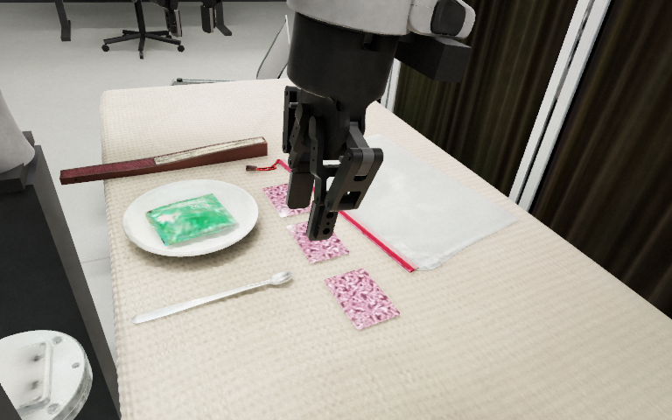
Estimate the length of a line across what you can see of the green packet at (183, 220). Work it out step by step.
Physical span ≈ 10.0 cm
Edge pixels: (154, 228), (225, 209)
Apparent span = sqrt((225 - 154)^2 + (228 - 209)^2) = 73 px
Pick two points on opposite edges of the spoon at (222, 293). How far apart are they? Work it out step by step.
Physical span ≈ 18.5 cm
Edge pixels: (131, 320), (293, 274)
Apparent span = sqrt((293 - 131)^2 + (320 - 274)^2) = 168 px
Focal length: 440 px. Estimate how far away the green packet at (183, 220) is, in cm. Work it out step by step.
Depth = focal length * physical span / apparent span = 440 * 10.0 / 73 = 60.3 cm
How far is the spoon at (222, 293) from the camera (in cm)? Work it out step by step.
Depth = focal length * physical span / apparent span = 440 * 18.5 / 168 = 48.5 cm
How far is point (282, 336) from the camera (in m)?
0.47
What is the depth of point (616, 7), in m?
0.74
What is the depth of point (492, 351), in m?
0.48
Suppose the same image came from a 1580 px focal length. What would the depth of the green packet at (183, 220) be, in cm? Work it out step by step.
Depth = focal length * physical span / apparent span = 1580 * 10.0 / 73 = 216.4 cm
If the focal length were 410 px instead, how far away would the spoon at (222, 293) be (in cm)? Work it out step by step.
Depth = focal length * physical span / apparent span = 410 * 18.5 / 168 = 45.1 cm
